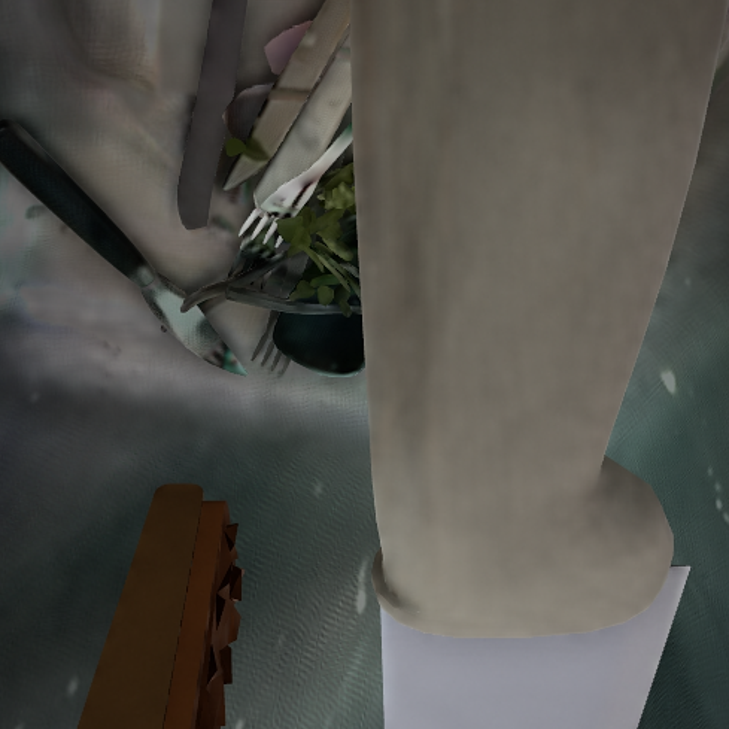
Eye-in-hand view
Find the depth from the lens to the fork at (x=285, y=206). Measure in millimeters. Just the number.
509
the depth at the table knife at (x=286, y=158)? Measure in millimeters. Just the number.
496
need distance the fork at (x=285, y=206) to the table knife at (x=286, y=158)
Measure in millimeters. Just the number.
24
